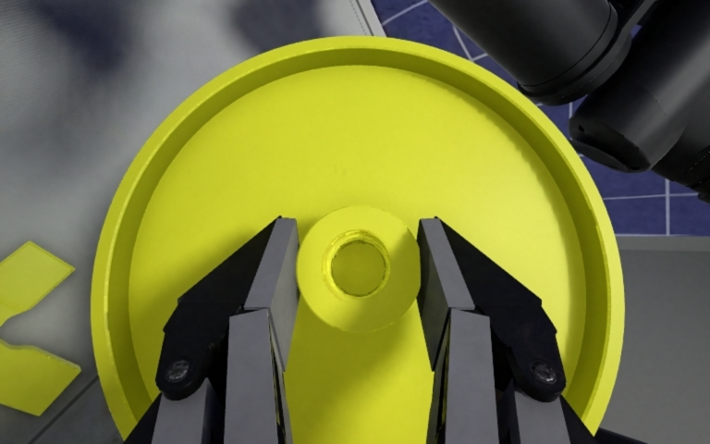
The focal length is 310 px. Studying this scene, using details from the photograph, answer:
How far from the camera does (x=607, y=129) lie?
0.797ft

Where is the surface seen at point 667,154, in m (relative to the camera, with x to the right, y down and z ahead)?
(0.258, -0.056, 0.253)

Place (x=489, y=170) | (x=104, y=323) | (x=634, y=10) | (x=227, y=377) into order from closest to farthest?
1. (x=227, y=377)
2. (x=104, y=323)
3. (x=489, y=170)
4. (x=634, y=10)

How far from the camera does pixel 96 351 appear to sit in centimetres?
10.6

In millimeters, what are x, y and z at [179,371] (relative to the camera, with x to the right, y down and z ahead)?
(-33, 28, 57)

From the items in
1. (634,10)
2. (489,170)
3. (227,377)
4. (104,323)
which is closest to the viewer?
(227,377)

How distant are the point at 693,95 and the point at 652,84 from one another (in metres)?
0.027

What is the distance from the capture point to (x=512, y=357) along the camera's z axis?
0.061 meters

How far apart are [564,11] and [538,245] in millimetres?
189

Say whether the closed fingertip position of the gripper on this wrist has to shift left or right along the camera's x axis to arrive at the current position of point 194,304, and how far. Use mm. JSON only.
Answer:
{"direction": "left", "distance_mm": 38}

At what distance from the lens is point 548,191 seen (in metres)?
0.128

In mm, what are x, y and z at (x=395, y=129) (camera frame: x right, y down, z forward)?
(17, -40, 133)

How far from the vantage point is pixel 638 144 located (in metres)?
0.235

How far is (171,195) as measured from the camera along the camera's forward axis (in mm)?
127

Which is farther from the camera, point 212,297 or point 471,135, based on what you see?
point 471,135

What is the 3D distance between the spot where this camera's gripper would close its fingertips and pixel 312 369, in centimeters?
5.0

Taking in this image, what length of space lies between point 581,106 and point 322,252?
291 millimetres

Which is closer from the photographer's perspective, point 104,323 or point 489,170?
point 104,323

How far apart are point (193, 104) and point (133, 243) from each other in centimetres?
6.1

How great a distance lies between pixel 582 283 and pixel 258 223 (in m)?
0.133

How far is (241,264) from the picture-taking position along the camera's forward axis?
3.23 inches

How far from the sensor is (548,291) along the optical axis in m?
0.121

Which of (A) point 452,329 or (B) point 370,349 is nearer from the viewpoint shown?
(A) point 452,329

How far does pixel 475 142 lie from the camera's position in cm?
13.2

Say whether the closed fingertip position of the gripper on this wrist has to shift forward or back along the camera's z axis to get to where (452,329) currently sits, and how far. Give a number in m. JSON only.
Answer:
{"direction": "back", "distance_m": 0.043}

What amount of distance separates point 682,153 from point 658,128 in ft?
0.145

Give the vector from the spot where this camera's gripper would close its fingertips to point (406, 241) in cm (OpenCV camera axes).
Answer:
(1.6, -0.3, -0.8)
